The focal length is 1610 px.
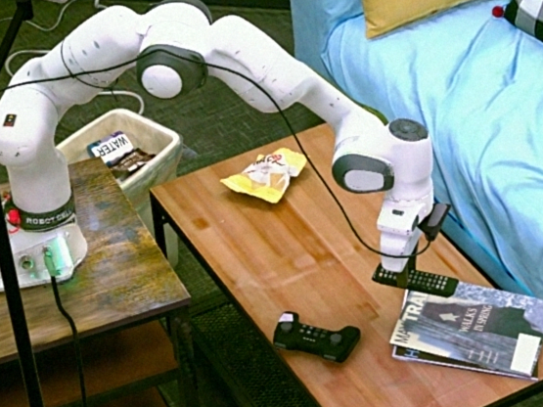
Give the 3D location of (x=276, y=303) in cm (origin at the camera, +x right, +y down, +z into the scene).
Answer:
(1.0, 19.7, 317.3)

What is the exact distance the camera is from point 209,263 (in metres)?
3.27

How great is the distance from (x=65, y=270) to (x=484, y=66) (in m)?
1.21

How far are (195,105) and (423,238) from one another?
134.5cm

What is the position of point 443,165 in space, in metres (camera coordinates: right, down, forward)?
(0.391, -0.086, 3.659)

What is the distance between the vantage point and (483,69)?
3.76 m

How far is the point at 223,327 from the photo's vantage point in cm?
380.2

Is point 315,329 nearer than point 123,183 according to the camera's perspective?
Yes

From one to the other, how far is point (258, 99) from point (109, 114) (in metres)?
1.11

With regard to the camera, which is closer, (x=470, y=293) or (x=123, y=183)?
(x=470, y=293)

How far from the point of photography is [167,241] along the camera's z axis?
3.89 metres

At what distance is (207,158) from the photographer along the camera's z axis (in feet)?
14.11

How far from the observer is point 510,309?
10.205 feet

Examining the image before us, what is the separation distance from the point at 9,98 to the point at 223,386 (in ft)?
3.38

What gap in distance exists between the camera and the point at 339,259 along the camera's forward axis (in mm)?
3264

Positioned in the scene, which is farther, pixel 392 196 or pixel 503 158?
pixel 503 158

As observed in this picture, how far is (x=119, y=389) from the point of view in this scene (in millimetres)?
3135

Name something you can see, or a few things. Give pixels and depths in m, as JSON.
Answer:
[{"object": "chip bag", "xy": [280, 162], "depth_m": 3.466}, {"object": "black game controller", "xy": [320, 344], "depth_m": 3.024}, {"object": "blue-grey magazine", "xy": [487, 332], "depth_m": 3.066}, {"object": "black remote control", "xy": [425, 286], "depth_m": 3.028}]
